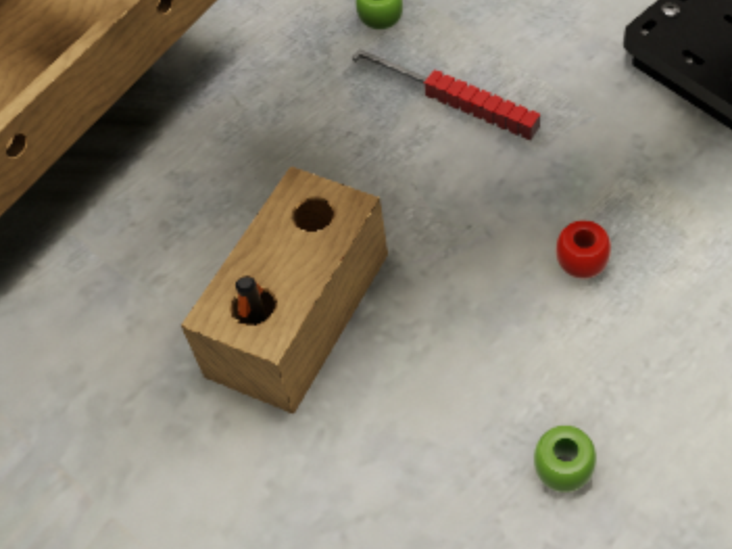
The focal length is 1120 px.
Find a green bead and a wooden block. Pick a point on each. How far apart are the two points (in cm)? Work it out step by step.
Green bead: pixel (553, 449), depth: about 50.9 cm
Wooden block: pixel (320, 247), depth: about 53.0 cm
Offset across the image: about 14.3 cm
Depth offset = 53.0 - 50.9 = 2.1 cm
Total distance = sqrt(offset across the image^2 + depth offset^2) = sqrt(14.3^2 + 2.1^2) = 14.5 cm
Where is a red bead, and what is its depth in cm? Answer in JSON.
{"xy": [580, 241], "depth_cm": 58.4}
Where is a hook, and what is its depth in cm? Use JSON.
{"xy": [501, 109], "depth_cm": 63.3}
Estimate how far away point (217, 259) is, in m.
0.59
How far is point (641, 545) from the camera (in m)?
0.50
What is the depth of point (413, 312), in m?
0.57
